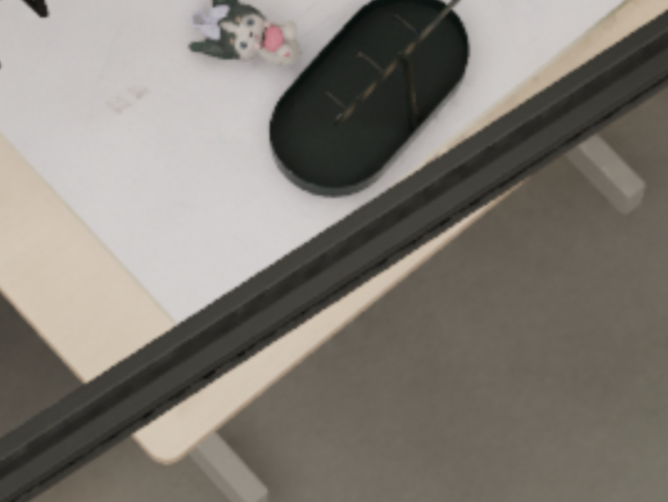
Looking through the camera, the surface at <389, 122> is about 4.5m away.
In the real scene, the black hook stand at <392, 50> and the surface at <63, 448> are separated by 2.0m, point to point.
The straight-line distance between the surface at <550, 129> and the surface at <416, 117> is 1.7m.
